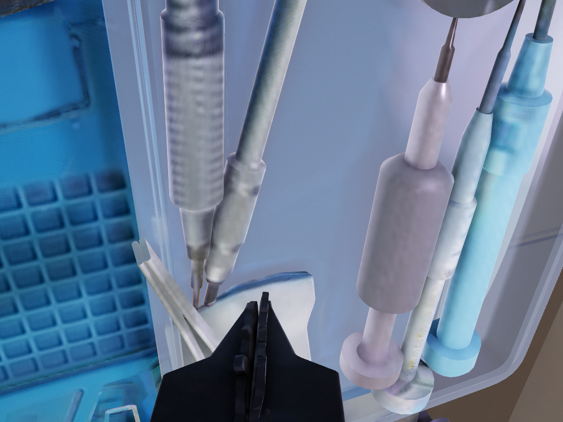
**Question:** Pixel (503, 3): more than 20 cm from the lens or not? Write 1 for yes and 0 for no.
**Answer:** 0

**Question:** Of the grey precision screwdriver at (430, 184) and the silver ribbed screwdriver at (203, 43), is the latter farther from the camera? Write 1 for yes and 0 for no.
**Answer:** 0

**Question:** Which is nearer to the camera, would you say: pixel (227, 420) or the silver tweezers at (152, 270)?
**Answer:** Should be pixel (227, 420).

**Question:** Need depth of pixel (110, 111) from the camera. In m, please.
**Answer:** Close to 0.136 m.

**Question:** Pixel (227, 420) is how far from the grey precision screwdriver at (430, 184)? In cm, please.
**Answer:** The distance is about 8.2 cm.

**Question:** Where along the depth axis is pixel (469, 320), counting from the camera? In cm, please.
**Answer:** Roughly 18.6 cm from the viewpoint.

